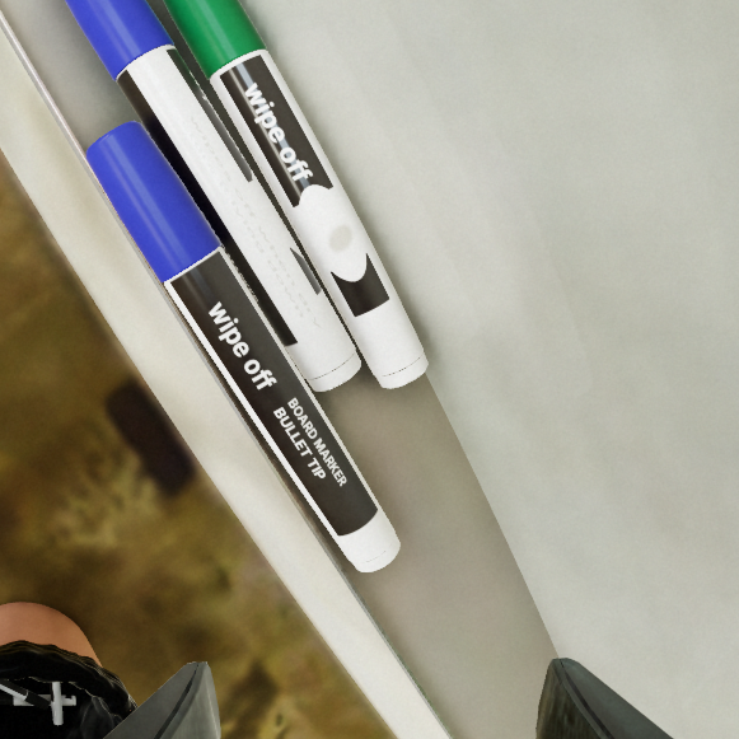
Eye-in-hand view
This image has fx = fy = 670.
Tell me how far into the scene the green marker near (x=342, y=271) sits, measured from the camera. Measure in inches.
6.8 inches or so.
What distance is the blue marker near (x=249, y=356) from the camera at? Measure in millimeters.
Roughly 163 millimeters from the viewpoint.
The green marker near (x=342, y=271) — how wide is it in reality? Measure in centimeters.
Probably around 1.7 centimeters.
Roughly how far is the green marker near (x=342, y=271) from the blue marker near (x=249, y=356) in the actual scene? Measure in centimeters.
My estimate is 3.5 centimeters.
